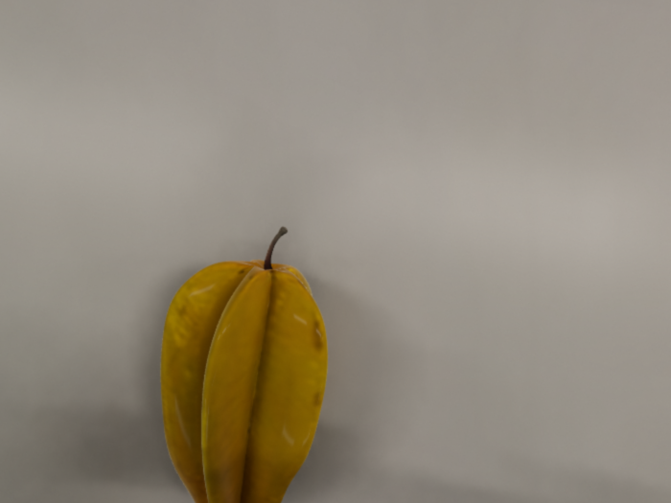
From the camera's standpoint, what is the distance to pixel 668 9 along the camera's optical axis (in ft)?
0.735

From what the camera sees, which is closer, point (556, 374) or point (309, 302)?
point (309, 302)

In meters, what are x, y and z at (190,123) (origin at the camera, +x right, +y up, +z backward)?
(-0.085, 0.075, -0.207)

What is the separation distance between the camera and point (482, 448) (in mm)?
223

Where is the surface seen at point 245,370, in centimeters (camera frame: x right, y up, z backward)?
(-3.6, -4.6, -14.9)

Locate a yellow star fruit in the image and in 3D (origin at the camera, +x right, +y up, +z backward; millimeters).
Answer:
(223, 386), at (-42, -49, -138)

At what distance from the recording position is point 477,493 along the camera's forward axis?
0.733ft

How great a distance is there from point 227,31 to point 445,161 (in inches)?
5.85

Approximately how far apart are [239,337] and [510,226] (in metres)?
0.165

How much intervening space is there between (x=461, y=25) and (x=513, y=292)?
6.24 inches

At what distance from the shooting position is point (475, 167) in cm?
21.9

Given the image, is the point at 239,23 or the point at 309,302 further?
the point at 239,23

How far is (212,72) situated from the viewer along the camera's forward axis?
8.16 inches

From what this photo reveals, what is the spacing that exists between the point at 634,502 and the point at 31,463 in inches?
13.30

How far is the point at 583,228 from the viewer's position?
0.224m

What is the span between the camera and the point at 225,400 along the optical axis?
0.463ft

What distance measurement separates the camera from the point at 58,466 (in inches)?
8.17
